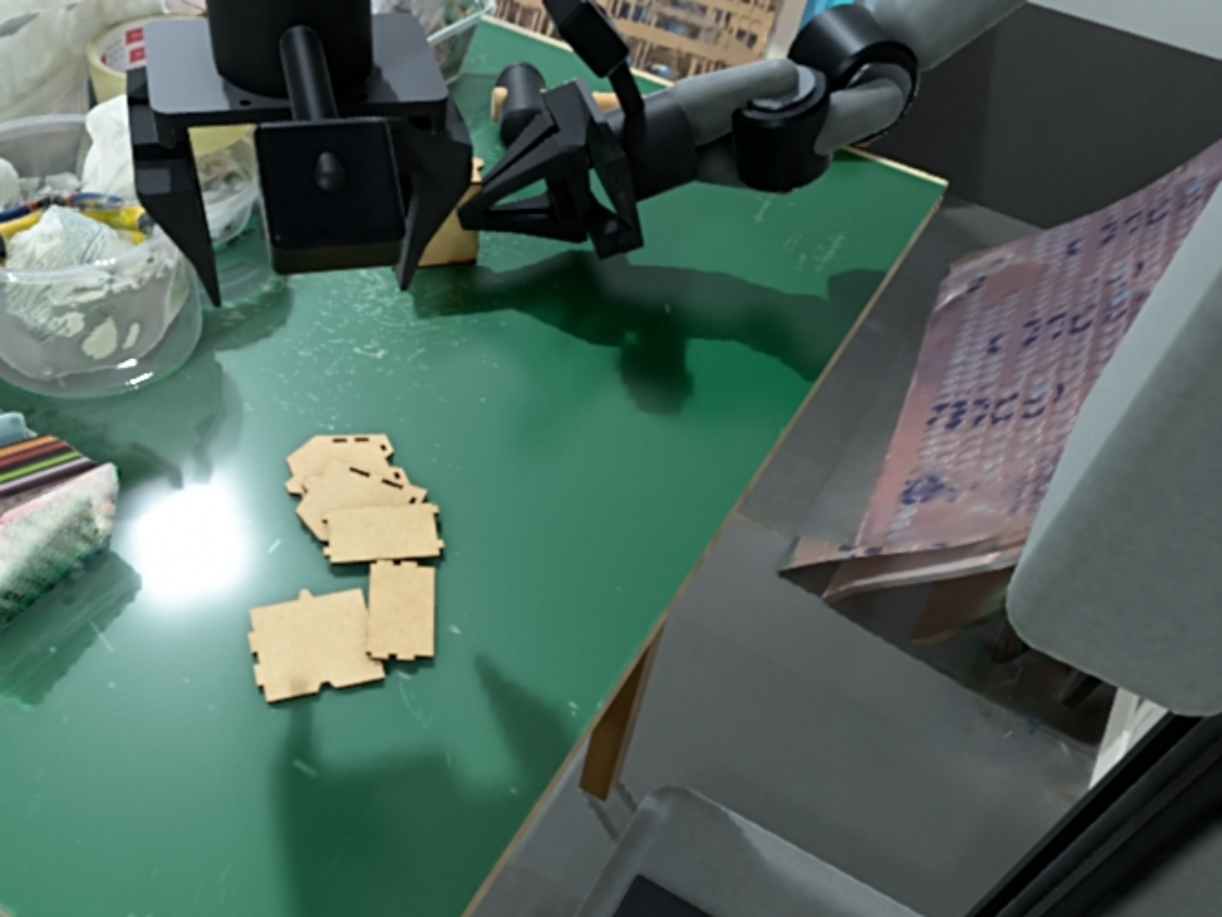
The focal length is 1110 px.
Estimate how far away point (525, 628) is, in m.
0.532
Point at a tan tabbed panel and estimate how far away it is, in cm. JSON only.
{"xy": [311, 632], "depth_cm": 51.7}
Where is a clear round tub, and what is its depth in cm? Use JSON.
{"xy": [77, 354], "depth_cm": 58.1}
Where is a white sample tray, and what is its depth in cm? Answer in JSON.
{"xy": [39, 548], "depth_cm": 50.4}
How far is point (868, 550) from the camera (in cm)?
159.2
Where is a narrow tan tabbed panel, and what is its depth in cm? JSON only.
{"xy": [399, 610], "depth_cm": 52.7}
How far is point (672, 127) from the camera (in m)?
0.650
